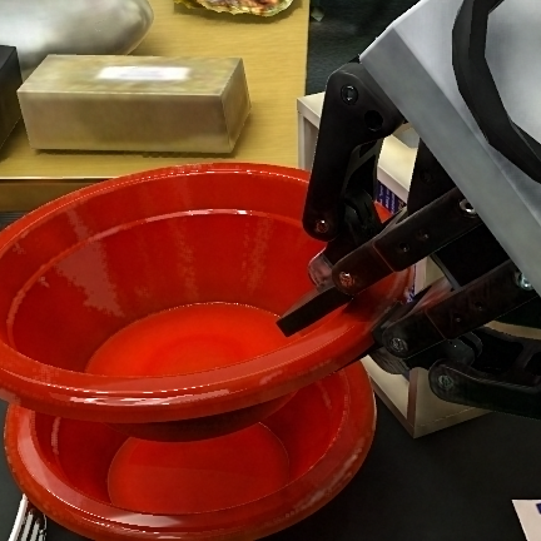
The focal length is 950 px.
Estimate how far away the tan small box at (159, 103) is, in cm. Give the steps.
True size: about 18.1 cm
Endpoints: (18, 101), (251, 105)
Apparent size = sqrt((251 - 18)^2 + (105 - 101)^2) = 233 px
Depth = focal length * true size / apparent size = 950 * 18.1 / 233 = 73.8 cm
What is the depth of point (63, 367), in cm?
37.8
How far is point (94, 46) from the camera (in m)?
0.81
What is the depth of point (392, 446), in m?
0.49
